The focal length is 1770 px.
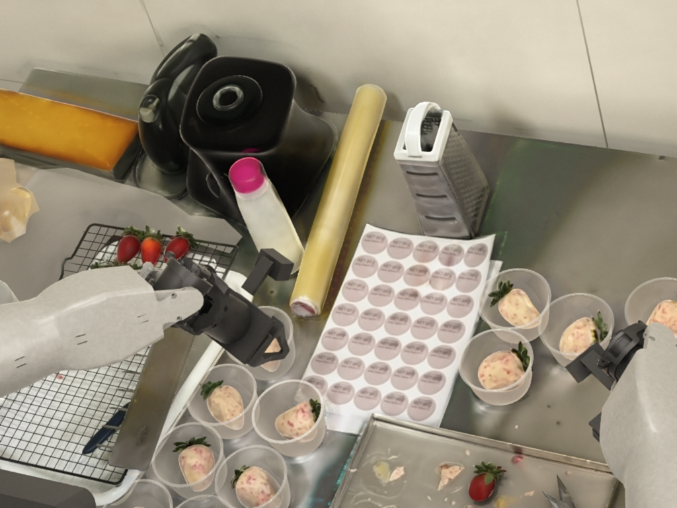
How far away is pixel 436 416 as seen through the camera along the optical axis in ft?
7.622

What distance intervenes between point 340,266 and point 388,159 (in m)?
0.202

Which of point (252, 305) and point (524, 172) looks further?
point (524, 172)

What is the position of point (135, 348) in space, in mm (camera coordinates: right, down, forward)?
(-236, 110, 2056)

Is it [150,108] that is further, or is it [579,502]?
[150,108]

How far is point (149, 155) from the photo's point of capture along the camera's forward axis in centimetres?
269.4

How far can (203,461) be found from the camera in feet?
7.633

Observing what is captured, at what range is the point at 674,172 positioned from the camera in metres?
2.473

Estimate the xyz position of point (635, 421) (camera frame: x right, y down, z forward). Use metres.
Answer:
(0.288, 0.162, 1.715)

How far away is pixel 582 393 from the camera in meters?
2.288

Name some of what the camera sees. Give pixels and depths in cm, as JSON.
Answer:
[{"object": "box grater", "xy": [424, 151], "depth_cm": 248.2}, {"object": "scraper blade", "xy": [153, 406], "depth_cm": 235.0}]

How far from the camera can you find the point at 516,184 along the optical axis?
8.314 feet

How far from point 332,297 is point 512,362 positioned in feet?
1.046

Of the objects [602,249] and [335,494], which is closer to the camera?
[335,494]

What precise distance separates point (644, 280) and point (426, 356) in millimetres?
310

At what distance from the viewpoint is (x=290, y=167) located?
2574 millimetres

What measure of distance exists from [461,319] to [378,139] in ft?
1.235

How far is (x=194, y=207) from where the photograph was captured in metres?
2.669
